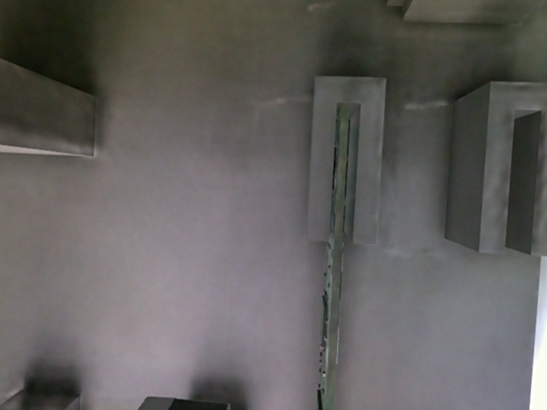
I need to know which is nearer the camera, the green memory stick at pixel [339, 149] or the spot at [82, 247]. Pretty sure it's the green memory stick at pixel [339, 149].
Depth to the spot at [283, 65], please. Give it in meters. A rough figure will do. Close to 0.12 metres.
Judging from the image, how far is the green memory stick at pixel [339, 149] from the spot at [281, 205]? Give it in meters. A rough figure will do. Around 0.04 metres, point to point.
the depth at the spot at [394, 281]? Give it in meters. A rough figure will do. That's 0.12 metres.
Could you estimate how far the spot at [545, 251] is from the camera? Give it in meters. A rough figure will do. About 0.10 metres.
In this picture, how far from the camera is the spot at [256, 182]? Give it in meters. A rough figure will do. 0.12 metres or so.
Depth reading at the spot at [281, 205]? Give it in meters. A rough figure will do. About 0.12 metres.
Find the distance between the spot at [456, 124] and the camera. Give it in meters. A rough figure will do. It's about 0.12 metres away.
